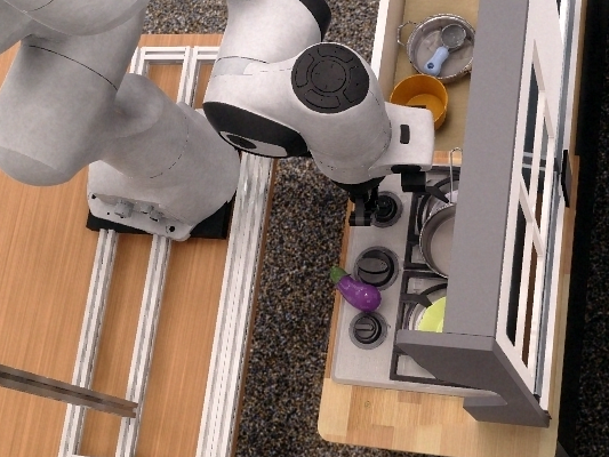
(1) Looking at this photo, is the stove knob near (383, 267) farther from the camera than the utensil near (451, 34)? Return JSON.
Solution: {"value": false}
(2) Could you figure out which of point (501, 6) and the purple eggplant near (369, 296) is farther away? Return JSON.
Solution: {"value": "purple eggplant near (369, 296)"}
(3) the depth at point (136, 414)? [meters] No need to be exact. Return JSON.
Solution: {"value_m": 1.3}
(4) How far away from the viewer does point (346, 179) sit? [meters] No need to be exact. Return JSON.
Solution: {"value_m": 1.1}
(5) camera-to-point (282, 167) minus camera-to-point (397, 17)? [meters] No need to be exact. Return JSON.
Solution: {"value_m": 0.5}
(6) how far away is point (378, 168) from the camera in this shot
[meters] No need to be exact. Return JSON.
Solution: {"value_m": 1.1}
